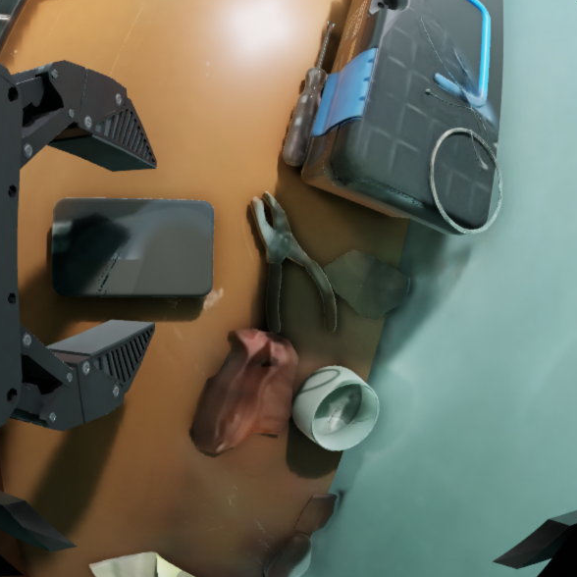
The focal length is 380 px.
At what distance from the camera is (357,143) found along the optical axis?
0.571ft

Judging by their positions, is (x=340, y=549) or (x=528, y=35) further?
(x=340, y=549)

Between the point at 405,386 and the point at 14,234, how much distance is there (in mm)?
267

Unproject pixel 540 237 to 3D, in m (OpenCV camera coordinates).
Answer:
(0.146, -0.028, 0.185)

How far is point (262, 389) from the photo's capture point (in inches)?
10.48

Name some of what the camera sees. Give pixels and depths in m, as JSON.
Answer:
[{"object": "pliers", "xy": [278, 246], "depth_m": 0.258}, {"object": "small white cup", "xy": [350, 418], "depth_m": 0.300}, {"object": "dark grey rectangular block", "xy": [155, 234], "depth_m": 0.221}, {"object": "flat grey-green scrap", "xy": [354, 269], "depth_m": 0.288}, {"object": "screwdriver", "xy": [306, 107], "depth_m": 0.246}, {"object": "reddish-brown cloth", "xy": [257, 362], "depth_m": 0.259}]

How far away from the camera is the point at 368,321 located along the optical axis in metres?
0.30

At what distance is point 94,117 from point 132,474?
0.25m

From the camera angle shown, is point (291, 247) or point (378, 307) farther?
point (378, 307)

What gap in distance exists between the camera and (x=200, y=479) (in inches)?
10.48

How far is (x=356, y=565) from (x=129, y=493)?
0.633 ft

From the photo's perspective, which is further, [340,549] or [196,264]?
[340,549]

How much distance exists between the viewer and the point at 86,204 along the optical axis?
205mm

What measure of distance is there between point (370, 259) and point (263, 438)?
16.2 centimetres

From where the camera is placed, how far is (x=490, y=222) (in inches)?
8.07

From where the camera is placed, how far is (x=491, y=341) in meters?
0.21

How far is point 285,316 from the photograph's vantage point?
275 mm

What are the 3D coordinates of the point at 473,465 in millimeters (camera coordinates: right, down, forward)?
(110, 107, 192)
